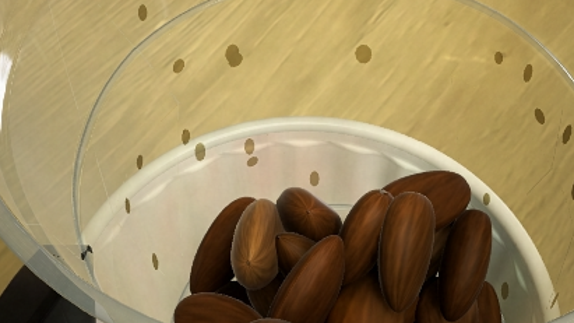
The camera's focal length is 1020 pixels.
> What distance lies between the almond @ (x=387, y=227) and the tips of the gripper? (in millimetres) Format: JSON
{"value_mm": 22}
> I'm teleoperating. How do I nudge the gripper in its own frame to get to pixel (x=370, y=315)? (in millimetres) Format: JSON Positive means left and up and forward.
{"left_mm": -6, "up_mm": -13, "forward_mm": 20}
